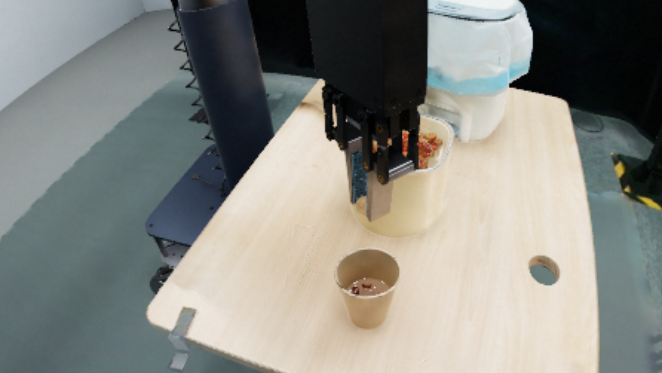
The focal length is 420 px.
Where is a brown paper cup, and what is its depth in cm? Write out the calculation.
Position in the image: (388, 277)
Endpoints: (342, 297), (400, 276)
Span in pixels = √((400 - 342)² + (297 - 276)²) = 62 px
Real span ≈ 7.1 cm
Depth = focal length · real span / span in pixels = 420 · 7.1 / 62 = 48.1 cm
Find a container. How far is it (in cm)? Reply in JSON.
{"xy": [431, 125], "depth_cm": 56.0}
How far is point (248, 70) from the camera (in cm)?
87.8
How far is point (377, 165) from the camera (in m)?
0.312
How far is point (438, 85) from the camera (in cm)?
64.2
